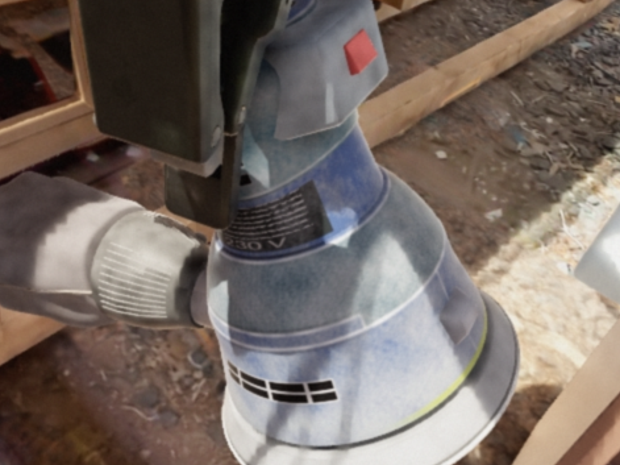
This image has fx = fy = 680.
What's the camera depth reading for the surface at [261, 459], in mm? Reply in plain English. Answer: The surface at [261, 459] sits about 251 mm away.
What depth does the camera see the surface at [212, 99] at, in mm? Reply in plain English. Answer: I'd estimate 149 mm.
How far from the camera would you say the surface at [335, 0] is, in mm? Reply in plain English. Answer: Somewhere near 200 mm.
How far apart are the surface at [194, 145] and the surface at [212, 99] in real space, point to point, in mm? Reply in plain English. Answer: About 11 mm, straight-line.
Guess how far the surface at [312, 351] is from the lens. [mm] Reply in plain English. Answer: 219 mm, roughly.
Distance of the surface at [194, 145] from the lens, in mm? Reply in plain English. Answer: 151 mm, roughly.
